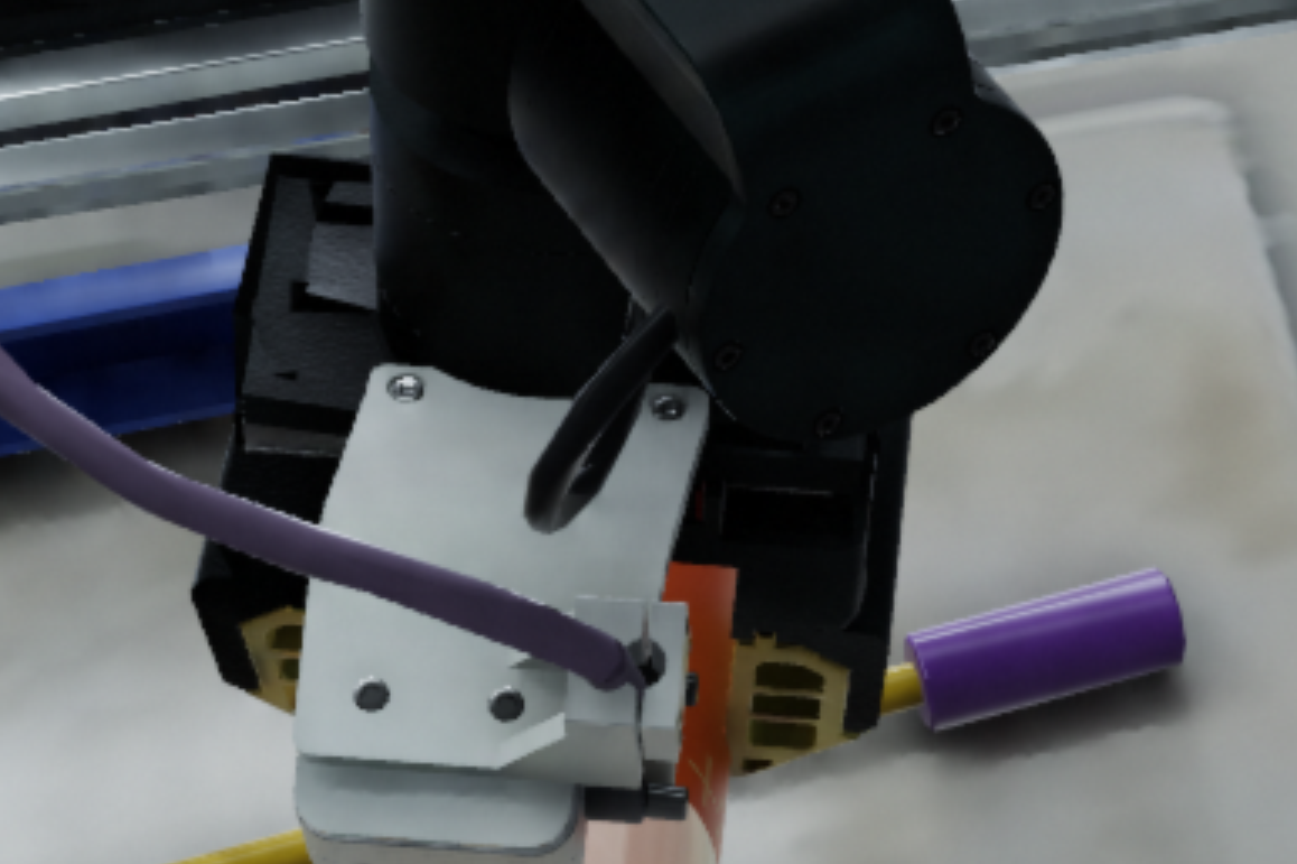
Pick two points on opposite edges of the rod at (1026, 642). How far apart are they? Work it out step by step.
Real size ≈ 1.9 cm
Opposite edges: (1016, 605), (1042, 701)
Size in pixels = √((1042 - 1016)² + (701 - 605)²) = 99 px
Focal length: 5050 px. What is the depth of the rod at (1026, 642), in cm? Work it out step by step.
Distance from the camera = focal length · real size / size in pixels = 5050 · 1.9 / 99 = 96.9 cm
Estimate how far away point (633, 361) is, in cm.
67.3
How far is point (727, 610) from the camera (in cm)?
85.8
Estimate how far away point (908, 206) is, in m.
0.670
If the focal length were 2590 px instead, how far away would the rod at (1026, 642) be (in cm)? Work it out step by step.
Distance from the camera = focal length · real size / size in pixels = 2590 · 1.9 / 99 = 49.7 cm
